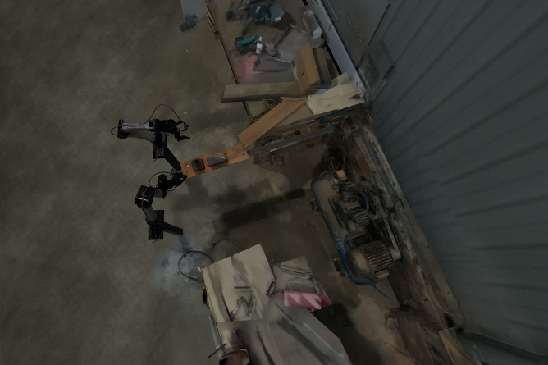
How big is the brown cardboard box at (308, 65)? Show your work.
True size ≈ 37.4 cm
Edges: (303, 45), (316, 94)
Apparent size = √((316 − 303)² + (94 − 45)²) = 51 px
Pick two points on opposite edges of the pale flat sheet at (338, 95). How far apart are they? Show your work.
True size ≈ 41.4 cm
Edges: (311, 112), (355, 86)
Apparent size = √((355 − 311)² + (112 − 86)²) = 51 px
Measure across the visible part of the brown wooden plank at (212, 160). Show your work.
True size ≈ 50.0 cm
Edges: (182, 171), (245, 150)
Apparent size = √((245 − 182)² + (171 − 150)²) = 66 px
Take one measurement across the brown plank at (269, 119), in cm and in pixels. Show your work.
True size ≈ 55.8 cm
Edges: (241, 142), (296, 99)
Apparent size = √((296 − 241)² + (142 − 99)²) = 70 px
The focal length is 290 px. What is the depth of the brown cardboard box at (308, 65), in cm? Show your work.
Depth = focal length × true size / apparent size = 290 × 37.4 / 51 = 212.7 cm
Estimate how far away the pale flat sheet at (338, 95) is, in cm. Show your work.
Depth = focal length × true size / apparent size = 290 × 41.4 / 51 = 235.4 cm
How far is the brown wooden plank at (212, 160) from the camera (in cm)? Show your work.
Depth = focal length × true size / apparent size = 290 × 50.0 / 66 = 219.7 cm
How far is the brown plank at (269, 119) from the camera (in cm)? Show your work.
Depth = focal length × true size / apparent size = 290 × 55.8 / 70 = 231.2 cm
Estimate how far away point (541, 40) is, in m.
1.074
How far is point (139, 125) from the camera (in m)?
1.967
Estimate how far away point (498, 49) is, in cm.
123.3
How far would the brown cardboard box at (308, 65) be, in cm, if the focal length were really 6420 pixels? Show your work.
Depth = focal length × true size / apparent size = 6420 × 37.4 / 51 = 4708.0 cm
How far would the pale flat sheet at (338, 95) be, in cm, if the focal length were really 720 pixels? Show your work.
Depth = focal length × true size / apparent size = 720 × 41.4 / 51 = 584.5 cm
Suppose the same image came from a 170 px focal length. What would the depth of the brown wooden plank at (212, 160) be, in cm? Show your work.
Depth = focal length × true size / apparent size = 170 × 50.0 / 66 = 128.8 cm
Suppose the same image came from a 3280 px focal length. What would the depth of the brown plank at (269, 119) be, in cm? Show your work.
Depth = focal length × true size / apparent size = 3280 × 55.8 / 70 = 2614.6 cm
